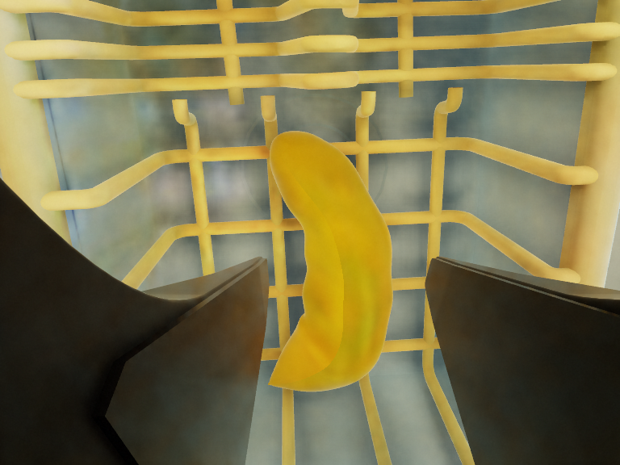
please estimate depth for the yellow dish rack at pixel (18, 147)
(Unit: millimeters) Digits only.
91

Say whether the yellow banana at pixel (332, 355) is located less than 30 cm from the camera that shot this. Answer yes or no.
yes

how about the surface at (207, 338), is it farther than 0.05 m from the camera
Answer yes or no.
yes

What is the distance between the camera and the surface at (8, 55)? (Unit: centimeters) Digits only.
8.6

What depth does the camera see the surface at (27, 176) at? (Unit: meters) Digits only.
0.093

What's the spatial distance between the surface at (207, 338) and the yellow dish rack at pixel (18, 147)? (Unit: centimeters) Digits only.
6.0

